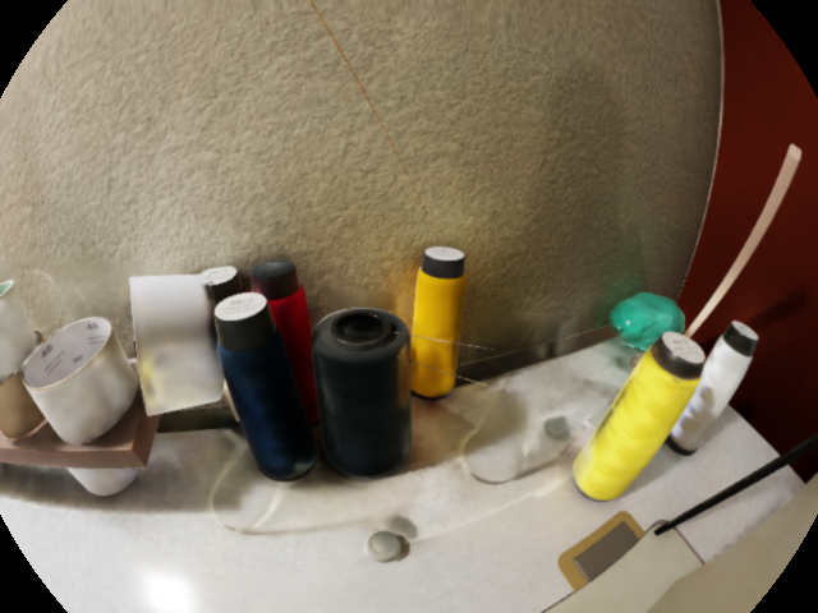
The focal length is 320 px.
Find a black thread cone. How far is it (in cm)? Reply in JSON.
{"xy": [377, 422], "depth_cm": 17.3}
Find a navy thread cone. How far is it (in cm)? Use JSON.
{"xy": [260, 342], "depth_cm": 14.5}
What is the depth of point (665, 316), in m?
0.31
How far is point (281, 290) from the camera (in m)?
0.18
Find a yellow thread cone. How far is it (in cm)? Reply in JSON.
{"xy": [670, 383], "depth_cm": 12.3}
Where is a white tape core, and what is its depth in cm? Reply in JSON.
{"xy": [78, 355], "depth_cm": 14.6}
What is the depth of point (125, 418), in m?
0.13
